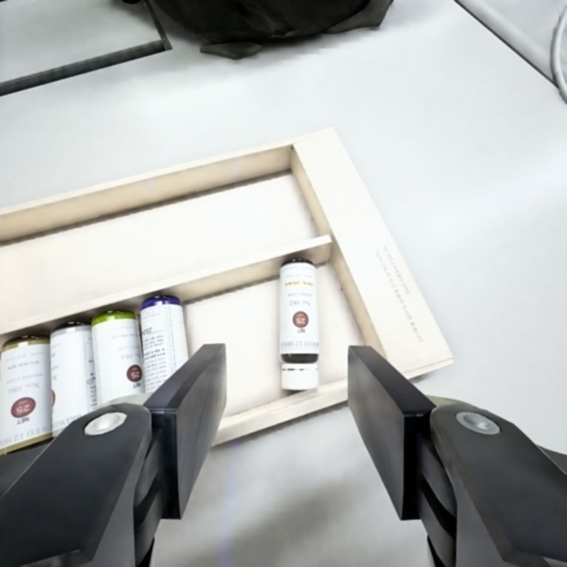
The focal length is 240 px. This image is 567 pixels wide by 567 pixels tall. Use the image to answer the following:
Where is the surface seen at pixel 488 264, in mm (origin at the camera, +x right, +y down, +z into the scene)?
(154, -14, 183)

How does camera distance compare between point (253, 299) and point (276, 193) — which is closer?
point (253, 299)

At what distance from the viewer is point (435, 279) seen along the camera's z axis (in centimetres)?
17.9

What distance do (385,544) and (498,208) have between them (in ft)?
0.802

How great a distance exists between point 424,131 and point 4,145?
38.3cm

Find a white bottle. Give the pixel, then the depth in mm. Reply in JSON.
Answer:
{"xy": [294, 315], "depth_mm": 143}

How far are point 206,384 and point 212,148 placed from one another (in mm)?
221

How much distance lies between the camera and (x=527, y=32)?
0.897 ft

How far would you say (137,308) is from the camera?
16.1cm

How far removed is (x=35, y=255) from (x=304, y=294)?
20.5cm

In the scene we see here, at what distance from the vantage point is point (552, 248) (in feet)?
0.614

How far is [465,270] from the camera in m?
0.181

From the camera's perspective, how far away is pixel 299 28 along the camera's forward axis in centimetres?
25.5

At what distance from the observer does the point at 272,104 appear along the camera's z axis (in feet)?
0.777

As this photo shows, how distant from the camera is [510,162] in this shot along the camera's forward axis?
0.702ft

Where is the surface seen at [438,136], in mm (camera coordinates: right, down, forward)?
(143, -135, 224)

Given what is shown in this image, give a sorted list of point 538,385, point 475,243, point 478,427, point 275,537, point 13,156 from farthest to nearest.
point 13,156 > point 475,243 > point 538,385 > point 275,537 > point 478,427

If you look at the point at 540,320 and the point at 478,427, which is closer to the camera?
the point at 478,427
